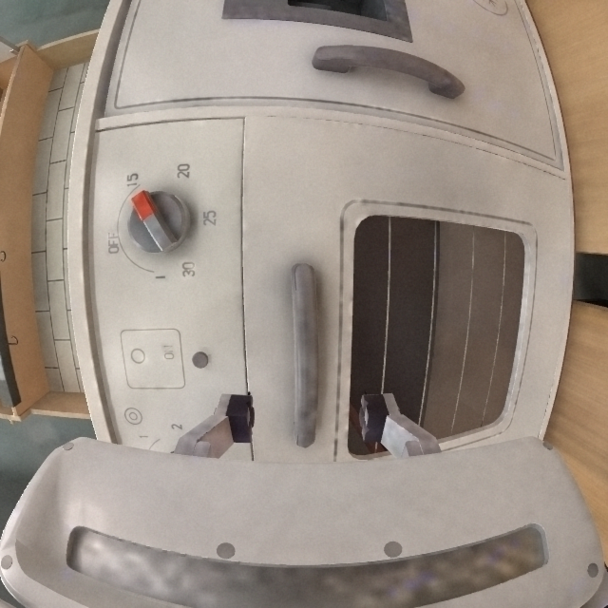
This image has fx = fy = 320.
Depth difference? the stove knob near (164, 215) vs. point (218, 477). [inches] Round it. Roughly 3 in farther from the camera.
I want to know how far point (587, 156) is from the camera. [inches] Round it. Roughly 9 in.
Give the depth of point (581, 123) relative to the camera. [inches] Round it. It's about 8 in away.
